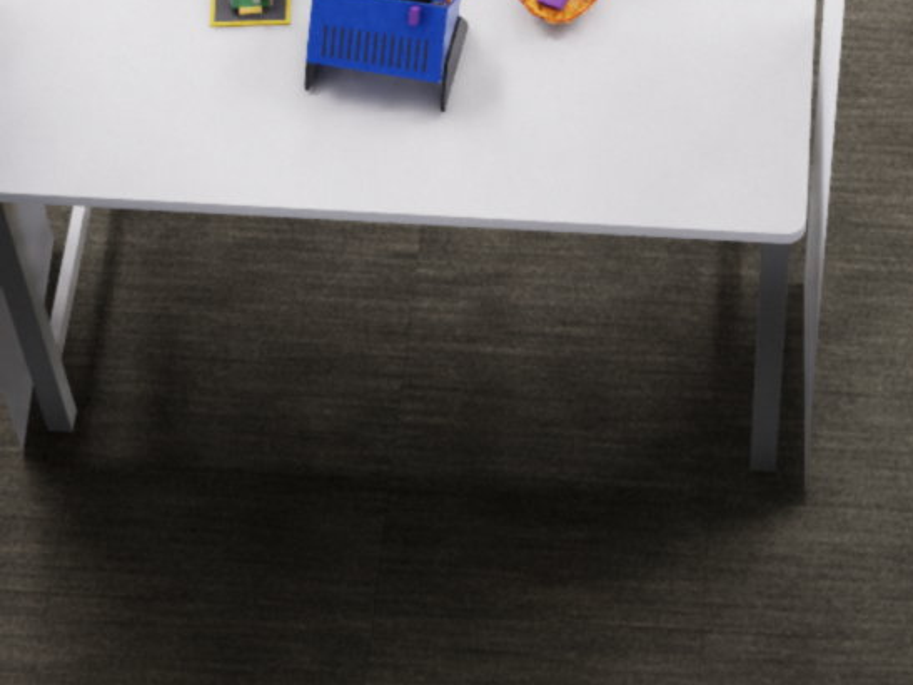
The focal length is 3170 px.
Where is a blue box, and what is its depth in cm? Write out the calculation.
Pixel: (343, 22)
Endpoints: (308, 28), (460, 52)
Apparent size = √((460 - 308)² + (52 - 28)²) = 154 px
Physical size ≈ 21.9 cm
Distance from the camera = focal length × physical size / apparent size = 3170 × 21.9 / 154 = 450.8 cm
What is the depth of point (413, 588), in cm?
484.0
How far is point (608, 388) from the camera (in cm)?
504.2
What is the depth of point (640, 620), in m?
4.808
